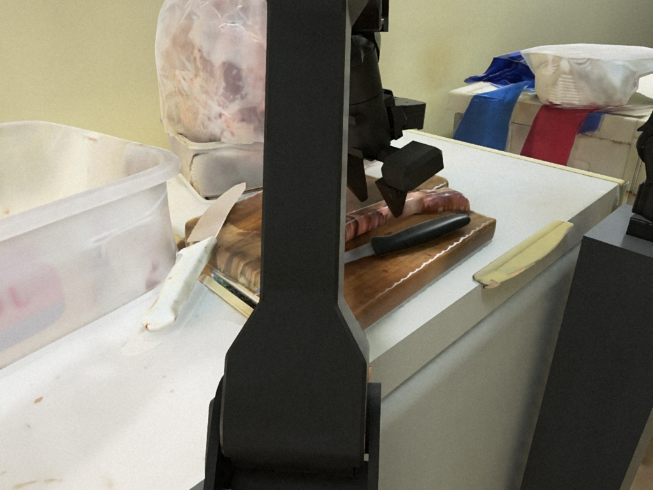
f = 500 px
1. Along the viewing direction, how far away is the red cloth seen at (551,137)? I need it in inches.
42.9
2. the white handled large knife seen at (185,284) or the point at (321,430) nearer to camera
point at (321,430)
3. If I'm looking through this camera, how far away is the point at (638,453)? I need it in inches.
30.3
4. Where along the depth axis is the point at (264,358), counting from the camera? I need it in inches.
9.3
